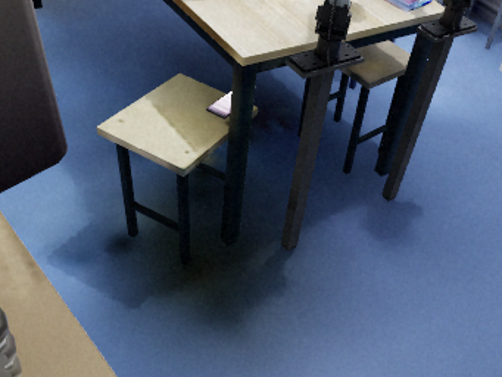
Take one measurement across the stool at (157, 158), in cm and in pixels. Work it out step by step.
Actual size ~ 55.0 cm
Opposite edges: (128, 229), (192, 78)
Size in the image = sqrt((192 - 128)**2 + (229 - 78)**2) = 164 px
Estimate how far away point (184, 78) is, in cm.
186.4
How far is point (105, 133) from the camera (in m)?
1.621
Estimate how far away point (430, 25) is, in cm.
175.9
